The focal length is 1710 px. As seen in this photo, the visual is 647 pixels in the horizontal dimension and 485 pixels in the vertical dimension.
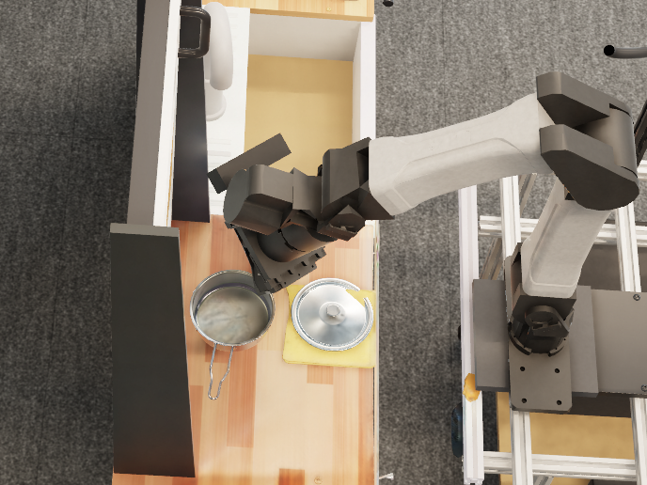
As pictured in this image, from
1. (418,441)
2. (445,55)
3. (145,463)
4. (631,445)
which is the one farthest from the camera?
(445,55)

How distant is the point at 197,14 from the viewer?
5.362 ft

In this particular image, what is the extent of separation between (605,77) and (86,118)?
0.870m

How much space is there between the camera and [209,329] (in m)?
1.921

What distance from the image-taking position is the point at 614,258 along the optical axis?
7.155 feet

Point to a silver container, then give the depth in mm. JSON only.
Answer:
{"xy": [228, 313], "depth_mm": 1931}

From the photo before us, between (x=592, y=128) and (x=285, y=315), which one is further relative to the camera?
(x=285, y=315)

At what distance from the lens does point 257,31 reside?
7.422ft

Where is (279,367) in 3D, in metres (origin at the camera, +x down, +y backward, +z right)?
(0.143, -1.959, -0.050)

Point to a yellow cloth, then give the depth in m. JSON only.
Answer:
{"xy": [302, 352], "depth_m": 1.967}

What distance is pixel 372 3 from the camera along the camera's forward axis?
2242 millimetres

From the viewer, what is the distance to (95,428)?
97.04 inches

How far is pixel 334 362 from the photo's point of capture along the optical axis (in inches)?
77.35

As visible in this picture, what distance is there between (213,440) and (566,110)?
56.6 cm

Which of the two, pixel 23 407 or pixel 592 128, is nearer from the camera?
pixel 592 128

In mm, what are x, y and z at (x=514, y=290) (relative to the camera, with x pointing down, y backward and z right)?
(53, -1870, 209)

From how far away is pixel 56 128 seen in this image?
2.720m

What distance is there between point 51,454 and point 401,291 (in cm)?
59.0

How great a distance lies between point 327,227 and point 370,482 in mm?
347
